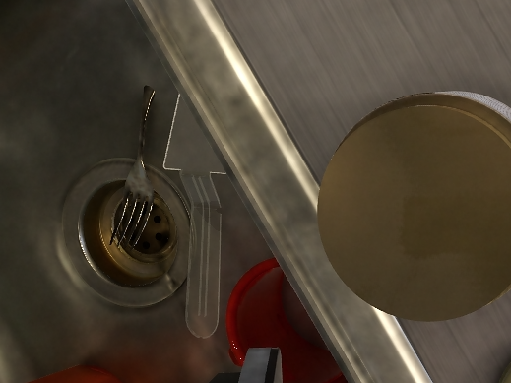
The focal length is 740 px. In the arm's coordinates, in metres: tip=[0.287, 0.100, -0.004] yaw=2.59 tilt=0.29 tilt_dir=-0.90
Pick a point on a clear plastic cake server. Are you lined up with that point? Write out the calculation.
Clear plastic cake server: pixel (201, 278)
Spot straight below the gripper: (494, 292)
Offset right in the picture ≈ -0.228 m
Offset up in the picture ≈ -0.079 m
Picture right, in the arm's axes = (cos(yaw), sin(yaw)) = (cos(2.59), sin(2.59)) = (-0.852, 0.524)
Picture up, in the arm's axes = (-sin(yaw), cos(yaw)) = (-0.524, -0.852)
Move = offset right × picture right + offset up × picture up = -0.228 × (-0.852, 0.524) + (-0.079) × (-0.524, -0.852) = (0.236, -0.052) m
Goal = tip + move = (0.287, 0.100) + (0.236, -0.052) = (0.523, 0.048) m
Length of the move = √(0.236² + (-0.052)²) = 0.242 m
Lined up (within 0.02 m)? 0.242 ≥ 0.02, so no
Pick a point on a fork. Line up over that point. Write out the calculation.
Fork: pixel (137, 176)
Spot straight below the gripper: (494, 292)
Offset right in the picture ≈ -0.277 m
Offset up in the picture ≈ -0.005 m, after correcting for the viewing angle (in raw pixels, the point is above the landing spot)
Picture right, in the arm's axes = (cos(yaw), sin(yaw)) = (cos(2.59), sin(2.59)) = (-0.852, 0.524)
Picture up, in the arm's axes = (-sin(yaw), cos(yaw)) = (-0.524, -0.852)
Move = offset right × picture right + offset up × picture up = -0.277 × (-0.852, 0.524) + (-0.005) × (-0.524, -0.852) = (0.239, -0.141) m
Goal = tip + move = (0.287, 0.100) + (0.239, -0.141) = (0.526, -0.041) m
Length of the move = √(0.239² + (-0.141)²) = 0.277 m
Already lined up (within 0.02 m)? 0.277 ≥ 0.02, so no
